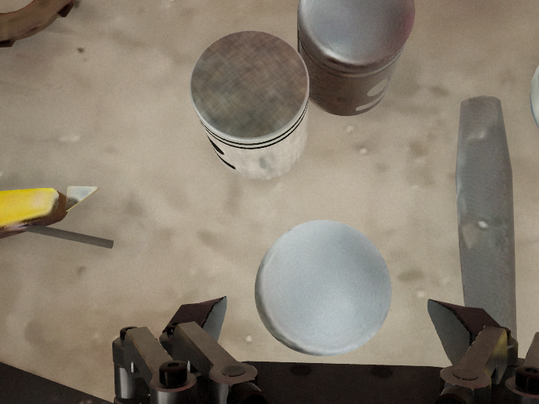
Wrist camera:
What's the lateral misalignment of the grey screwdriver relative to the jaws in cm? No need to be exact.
14 cm left
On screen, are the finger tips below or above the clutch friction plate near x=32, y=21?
Below
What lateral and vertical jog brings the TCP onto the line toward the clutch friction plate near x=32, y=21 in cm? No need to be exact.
18 cm left, 14 cm up
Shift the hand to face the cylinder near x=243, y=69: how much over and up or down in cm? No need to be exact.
4 cm left, 10 cm up
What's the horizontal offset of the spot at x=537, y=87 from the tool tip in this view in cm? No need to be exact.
12 cm right
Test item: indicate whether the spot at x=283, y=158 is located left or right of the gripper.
Left
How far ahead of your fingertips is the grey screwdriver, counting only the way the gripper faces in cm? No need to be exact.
Approximately 6 cm
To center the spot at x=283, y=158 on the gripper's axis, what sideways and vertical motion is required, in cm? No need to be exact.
2 cm left, 6 cm up
